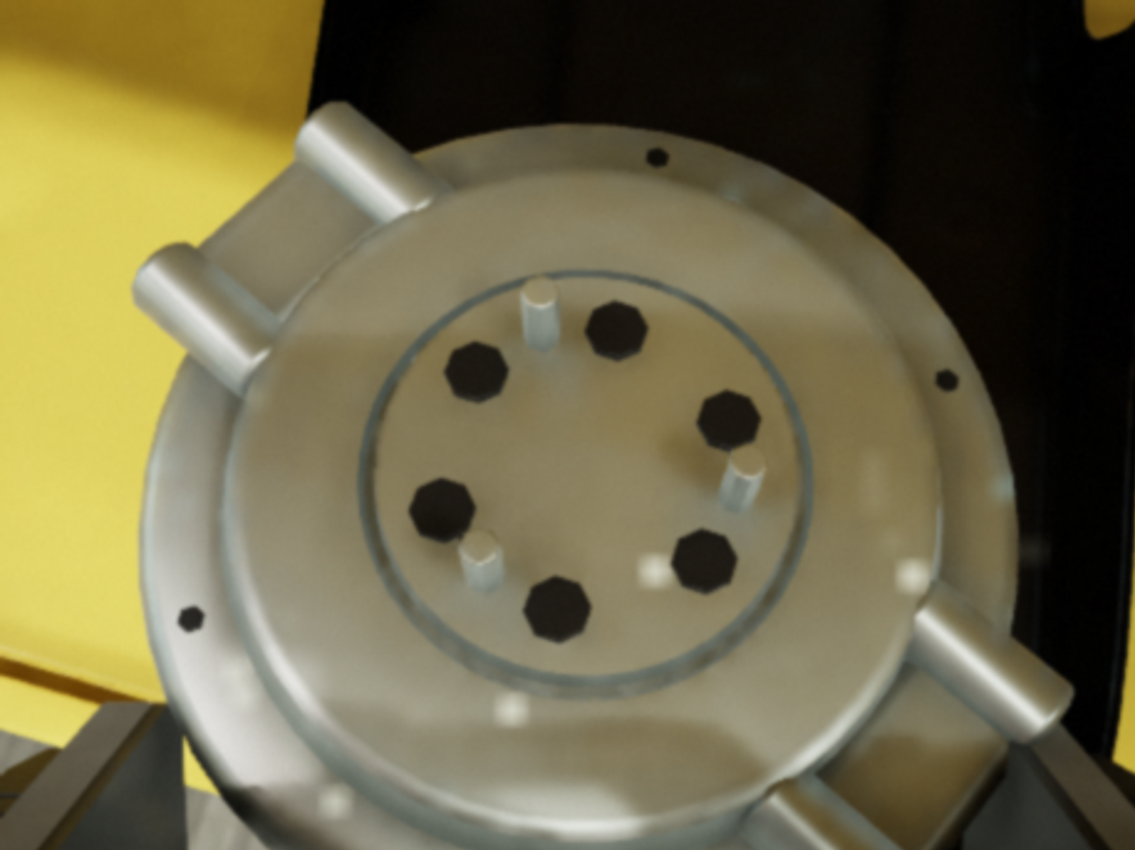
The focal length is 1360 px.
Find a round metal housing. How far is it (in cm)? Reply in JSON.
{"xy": [724, 499], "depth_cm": 13.3}
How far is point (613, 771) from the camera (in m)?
0.128
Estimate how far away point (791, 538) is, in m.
0.138
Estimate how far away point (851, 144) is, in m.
0.277
